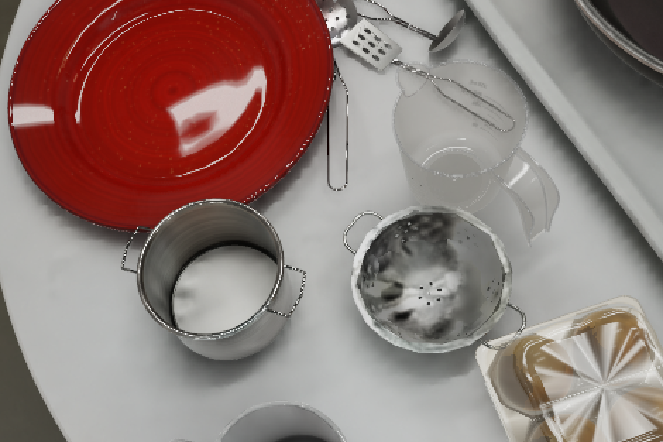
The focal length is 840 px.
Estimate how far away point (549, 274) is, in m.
0.567
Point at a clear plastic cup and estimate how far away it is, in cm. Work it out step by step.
Pixel: (439, 124)
Edge pixels: (406, 176), (526, 133)
Apparent size = sqrt((526 - 406)^2 + (176 - 133)^2) = 127 px
Physical size ≈ 8.2 cm
Depth = focal length * physical size / apparent size = 840 * 8.2 / 127 = 54.2 cm
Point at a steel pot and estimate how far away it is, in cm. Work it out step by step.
Pixel: (209, 266)
Edge pixels: (170, 213), (266, 347)
Apparent size = sqrt((266 - 170)^2 + (347 - 213)^2) = 165 px
Physical size ≈ 11.1 cm
Depth = focal length * physical size / apparent size = 840 * 11.1 / 165 = 56.5 cm
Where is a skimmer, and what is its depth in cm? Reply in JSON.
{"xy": [343, 33], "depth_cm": 65.8}
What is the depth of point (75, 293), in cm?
62.4
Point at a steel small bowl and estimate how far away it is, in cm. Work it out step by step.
Pixel: (395, 317)
Edge pixels: (352, 289), (511, 269)
Apparent size = sqrt((511 - 352)^2 + (289 - 269)^2) = 160 px
Physical size ≈ 10.0 cm
Depth = focal length * physical size / apparent size = 840 * 10.0 / 160 = 52.5 cm
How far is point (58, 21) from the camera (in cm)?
68.7
